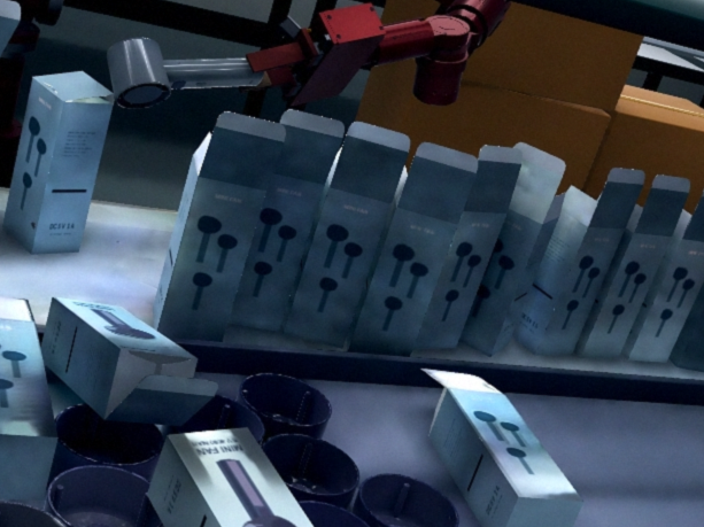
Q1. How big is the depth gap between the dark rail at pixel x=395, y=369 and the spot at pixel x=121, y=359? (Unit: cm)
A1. 33 cm

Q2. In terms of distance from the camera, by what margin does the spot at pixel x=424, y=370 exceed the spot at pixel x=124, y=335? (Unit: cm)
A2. 24 cm

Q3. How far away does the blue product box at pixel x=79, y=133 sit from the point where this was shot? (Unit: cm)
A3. 123 cm

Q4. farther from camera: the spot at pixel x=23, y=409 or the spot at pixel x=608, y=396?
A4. The spot at pixel x=608, y=396

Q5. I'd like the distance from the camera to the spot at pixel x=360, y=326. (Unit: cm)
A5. 127 cm

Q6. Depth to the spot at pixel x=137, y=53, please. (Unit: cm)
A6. 123 cm

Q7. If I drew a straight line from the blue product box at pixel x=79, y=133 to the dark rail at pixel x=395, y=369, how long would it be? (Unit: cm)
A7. 42 cm

